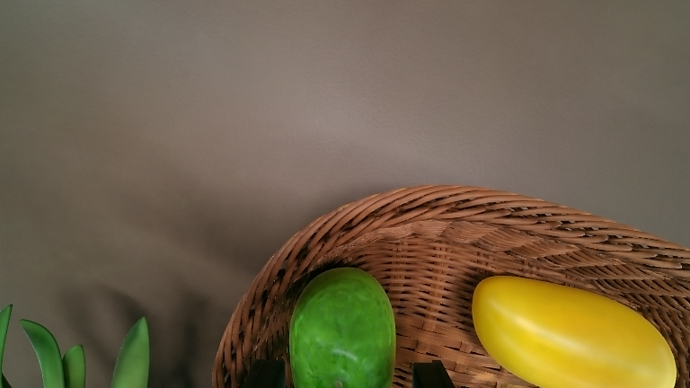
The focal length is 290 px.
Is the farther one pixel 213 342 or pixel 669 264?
pixel 213 342

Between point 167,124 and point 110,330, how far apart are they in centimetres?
16.7

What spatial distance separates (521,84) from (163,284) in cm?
30.9

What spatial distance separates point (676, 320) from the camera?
189 millimetres

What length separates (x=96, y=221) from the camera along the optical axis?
0.219m

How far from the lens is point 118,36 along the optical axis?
0.688 feet

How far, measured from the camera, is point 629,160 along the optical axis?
0.706 ft

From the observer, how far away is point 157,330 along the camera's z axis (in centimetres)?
22.5

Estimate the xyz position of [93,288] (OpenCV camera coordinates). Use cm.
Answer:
(-19.4, 7.3, 22.3)

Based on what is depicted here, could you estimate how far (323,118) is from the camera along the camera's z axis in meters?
0.213

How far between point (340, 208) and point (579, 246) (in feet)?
0.416

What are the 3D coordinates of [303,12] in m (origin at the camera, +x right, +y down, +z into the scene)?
(-0.030, -0.131, 0.208)

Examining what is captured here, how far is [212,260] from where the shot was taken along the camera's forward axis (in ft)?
0.725

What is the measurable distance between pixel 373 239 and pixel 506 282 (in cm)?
8.5

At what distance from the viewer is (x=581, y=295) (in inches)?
6.67

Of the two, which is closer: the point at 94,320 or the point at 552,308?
the point at 552,308

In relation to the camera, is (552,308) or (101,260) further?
(101,260)
